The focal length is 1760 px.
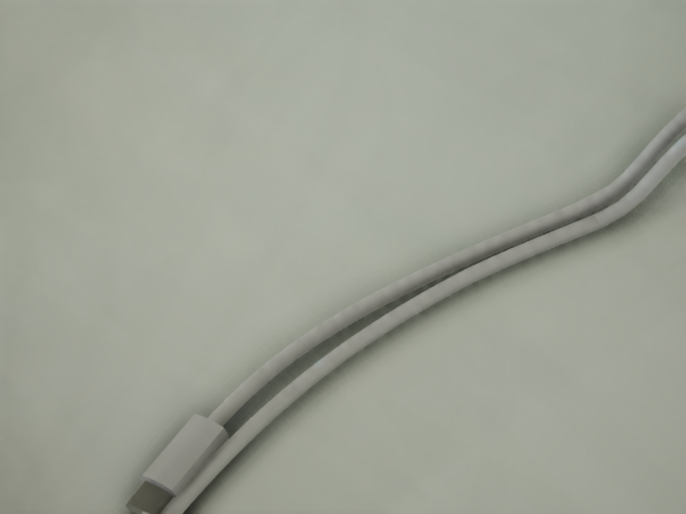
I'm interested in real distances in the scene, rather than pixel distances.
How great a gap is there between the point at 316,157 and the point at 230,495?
106 millimetres

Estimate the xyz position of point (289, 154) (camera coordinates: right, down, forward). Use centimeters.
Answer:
(-1.4, -2.7, 46.3)

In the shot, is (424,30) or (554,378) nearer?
(554,378)

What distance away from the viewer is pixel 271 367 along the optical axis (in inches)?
16.15

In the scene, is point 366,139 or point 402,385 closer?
point 402,385

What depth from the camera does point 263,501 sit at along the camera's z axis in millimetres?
391

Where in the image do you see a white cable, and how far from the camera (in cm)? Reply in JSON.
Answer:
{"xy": [639, 192], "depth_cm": 43.0}

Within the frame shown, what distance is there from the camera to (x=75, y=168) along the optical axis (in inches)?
18.41

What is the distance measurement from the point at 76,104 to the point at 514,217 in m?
0.128

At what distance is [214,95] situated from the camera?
0.481 metres

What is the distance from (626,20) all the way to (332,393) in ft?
0.480

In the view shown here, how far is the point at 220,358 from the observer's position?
419 mm

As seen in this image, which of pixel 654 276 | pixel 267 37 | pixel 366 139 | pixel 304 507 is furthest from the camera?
pixel 267 37

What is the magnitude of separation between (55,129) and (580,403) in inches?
6.60

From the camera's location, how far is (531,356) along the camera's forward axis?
410mm

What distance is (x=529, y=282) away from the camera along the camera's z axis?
425mm

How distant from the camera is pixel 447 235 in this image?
438 mm

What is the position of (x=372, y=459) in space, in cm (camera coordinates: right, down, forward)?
(0.7, 4.5, 39.6)
